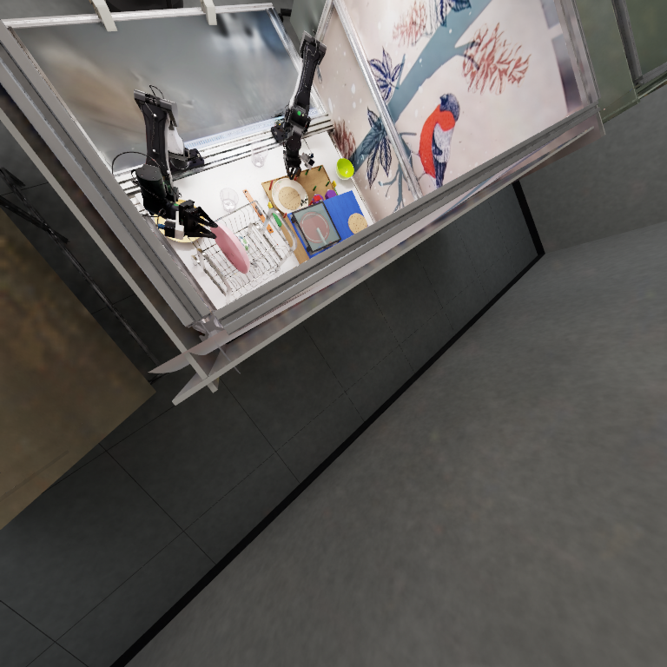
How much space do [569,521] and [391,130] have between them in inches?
77.17

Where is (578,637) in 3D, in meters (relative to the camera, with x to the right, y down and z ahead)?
(0.807, 1.002, 0.784)

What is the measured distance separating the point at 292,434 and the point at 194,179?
1.906 m

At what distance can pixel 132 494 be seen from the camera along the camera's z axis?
1.625m

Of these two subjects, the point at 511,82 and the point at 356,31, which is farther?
the point at 356,31

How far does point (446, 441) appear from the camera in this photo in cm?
170.1

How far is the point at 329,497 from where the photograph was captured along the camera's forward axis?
182.2 cm

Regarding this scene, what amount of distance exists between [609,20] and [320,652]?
8.922 feet

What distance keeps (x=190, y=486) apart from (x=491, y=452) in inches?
82.25

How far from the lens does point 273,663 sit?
3.745 feet

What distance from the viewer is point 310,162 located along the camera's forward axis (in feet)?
3.920

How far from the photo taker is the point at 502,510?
1187 millimetres

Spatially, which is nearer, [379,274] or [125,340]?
[125,340]

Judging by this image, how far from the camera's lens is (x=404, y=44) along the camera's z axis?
98.3 cm

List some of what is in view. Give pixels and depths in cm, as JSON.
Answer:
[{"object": "metal dish rack", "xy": [274, 210], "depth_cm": 88.9}, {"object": "pink plate", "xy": [241, 261], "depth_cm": 92.6}, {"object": "white plate", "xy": [304, 195], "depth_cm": 131.6}]

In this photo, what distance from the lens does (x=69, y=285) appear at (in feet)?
4.990

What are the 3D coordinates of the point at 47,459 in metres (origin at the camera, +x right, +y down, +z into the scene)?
(-0.545, 0.241, 0.454)

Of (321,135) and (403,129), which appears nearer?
(403,129)
